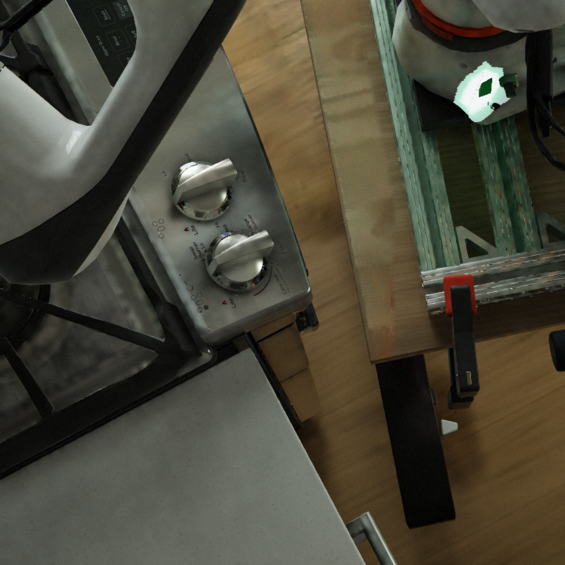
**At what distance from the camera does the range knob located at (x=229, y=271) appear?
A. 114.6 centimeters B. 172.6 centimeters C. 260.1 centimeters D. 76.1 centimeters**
A

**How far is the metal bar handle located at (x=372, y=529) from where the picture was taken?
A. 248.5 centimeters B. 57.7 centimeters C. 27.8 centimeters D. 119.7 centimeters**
D

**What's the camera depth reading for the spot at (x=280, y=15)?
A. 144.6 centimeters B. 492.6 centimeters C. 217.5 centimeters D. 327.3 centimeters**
C

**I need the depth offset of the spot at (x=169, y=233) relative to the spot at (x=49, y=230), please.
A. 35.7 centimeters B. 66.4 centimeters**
A

